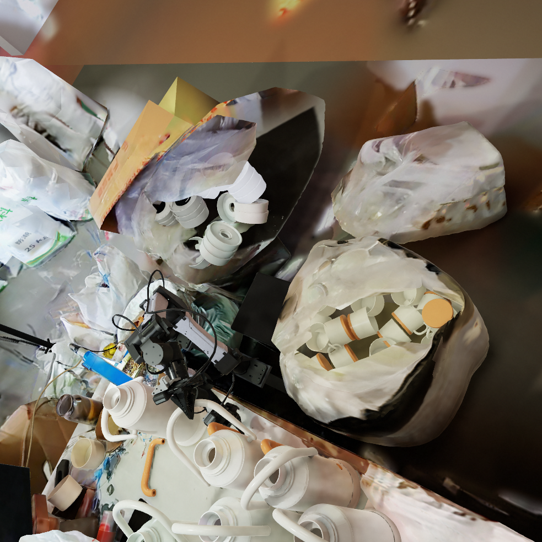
distance from the thermos near (280, 467) to the spot at pixel (160, 349) is roughly 0.41 m
From where the picture was taken, the thermos near (280, 467) is about 1.26 m away.
The depth of the spot at pixel (160, 349) is 1.35 m.
Of the spot at pixel (444, 169) and the spot at pixel (283, 256), the one with the larger depth is the spot at pixel (283, 256).
The camera is separated from the spot at pixel (145, 225) by 2.52 m.
Straight-line distance, the spot at pixel (444, 169) to the spot at pixel (145, 225): 1.36 m.
The vector from the spot at pixel (283, 256) to the spot at pixel (37, 447) has a length of 1.63 m.
